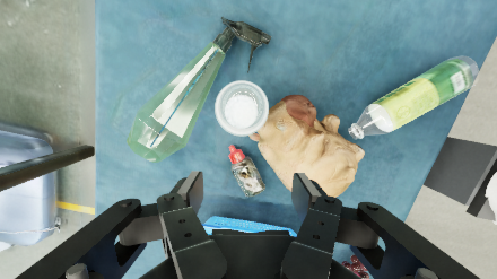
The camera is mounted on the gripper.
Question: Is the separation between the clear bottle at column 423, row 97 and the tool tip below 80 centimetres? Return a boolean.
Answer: true

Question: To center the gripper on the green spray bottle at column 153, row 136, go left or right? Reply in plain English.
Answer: Relative to the gripper, the green spray bottle at column 153, row 136 is on the left.

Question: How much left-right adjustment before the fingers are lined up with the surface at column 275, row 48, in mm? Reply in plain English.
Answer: The lateral move that lines the hand up with the surface at column 275, row 48 is 53 millimetres to the right.

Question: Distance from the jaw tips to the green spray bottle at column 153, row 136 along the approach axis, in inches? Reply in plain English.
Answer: Ignoring sideways offset, the green spray bottle at column 153, row 136 is ahead of the fingertips along the tool axis by 8.3 inches.

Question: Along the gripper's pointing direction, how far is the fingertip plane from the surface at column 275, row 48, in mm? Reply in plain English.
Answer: Depth-wise, along the approach, the surface at column 275, row 48 lies in front of the fingers by 297 millimetres.

